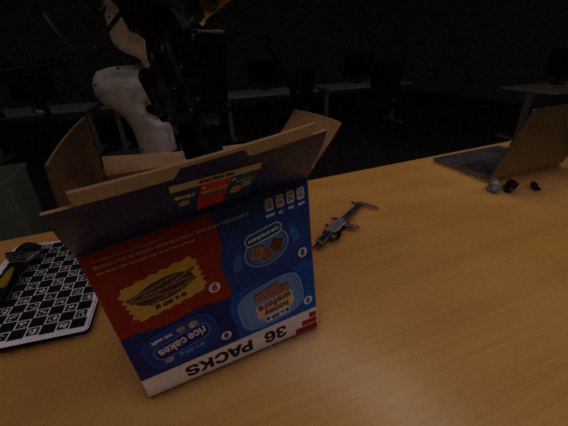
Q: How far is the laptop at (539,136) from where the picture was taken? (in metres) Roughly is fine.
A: ~0.83 m
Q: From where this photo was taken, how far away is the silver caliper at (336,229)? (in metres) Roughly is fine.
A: ~0.68 m
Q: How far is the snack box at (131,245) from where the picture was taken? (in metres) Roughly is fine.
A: ~0.27 m
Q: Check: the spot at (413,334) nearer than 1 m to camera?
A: yes
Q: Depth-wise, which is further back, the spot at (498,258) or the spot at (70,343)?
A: the spot at (498,258)
